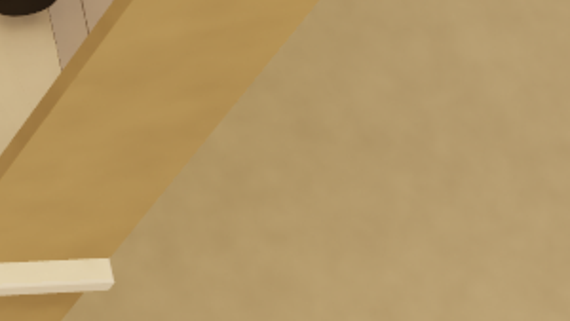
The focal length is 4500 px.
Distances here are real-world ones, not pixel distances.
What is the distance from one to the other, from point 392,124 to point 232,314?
0.613 feet

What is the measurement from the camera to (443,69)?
289.4cm

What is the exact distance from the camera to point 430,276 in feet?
9.254

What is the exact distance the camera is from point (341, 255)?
2.803m

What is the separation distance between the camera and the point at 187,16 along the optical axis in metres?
1.726

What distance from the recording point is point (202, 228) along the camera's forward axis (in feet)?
9.099

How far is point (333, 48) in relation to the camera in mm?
2869

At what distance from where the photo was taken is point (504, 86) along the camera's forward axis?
290.6cm

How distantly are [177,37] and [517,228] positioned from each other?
1.138 meters

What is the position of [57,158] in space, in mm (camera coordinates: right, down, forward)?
(-92, -1, 1827)

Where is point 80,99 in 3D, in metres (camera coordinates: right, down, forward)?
(-0.081, -0.024, 1.777)

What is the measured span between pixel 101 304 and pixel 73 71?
97.2 centimetres

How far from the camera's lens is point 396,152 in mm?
2852

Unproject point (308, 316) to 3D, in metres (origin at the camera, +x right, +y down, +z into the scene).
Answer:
(0.015, 0.096, 2.774)

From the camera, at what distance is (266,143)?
281.8cm

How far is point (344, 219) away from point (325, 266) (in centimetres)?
3.8
